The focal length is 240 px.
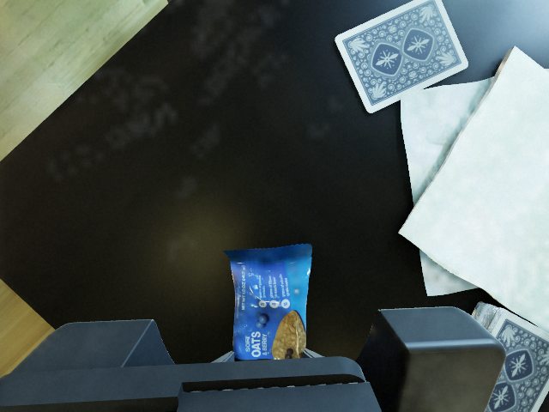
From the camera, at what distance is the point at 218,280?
18.1 centimetres

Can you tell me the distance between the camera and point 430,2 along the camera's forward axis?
0.183 meters

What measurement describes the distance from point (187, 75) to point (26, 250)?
0.171 metres

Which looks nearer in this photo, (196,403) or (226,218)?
(196,403)

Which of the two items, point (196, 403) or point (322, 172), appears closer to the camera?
point (196, 403)

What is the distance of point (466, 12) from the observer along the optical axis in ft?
0.611

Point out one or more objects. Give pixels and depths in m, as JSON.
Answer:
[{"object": "playing card", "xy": [383, 72], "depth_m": 0.182}, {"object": "blue snack bar", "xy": [274, 290], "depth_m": 0.135}, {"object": "napkin", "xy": [431, 140], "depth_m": 0.185}]

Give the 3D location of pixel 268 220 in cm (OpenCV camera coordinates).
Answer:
(-0.4, 1.1, 18.2)

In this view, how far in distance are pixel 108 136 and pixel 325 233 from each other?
0.174 meters

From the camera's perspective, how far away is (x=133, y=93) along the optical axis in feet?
0.574

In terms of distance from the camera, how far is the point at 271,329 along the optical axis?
136 millimetres

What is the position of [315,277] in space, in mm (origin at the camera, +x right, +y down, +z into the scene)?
(31, 55, 185)

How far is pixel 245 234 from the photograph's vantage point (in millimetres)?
181

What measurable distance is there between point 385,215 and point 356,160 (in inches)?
1.89

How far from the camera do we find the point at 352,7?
182 mm

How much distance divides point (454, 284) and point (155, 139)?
254 millimetres

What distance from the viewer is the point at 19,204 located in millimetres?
173
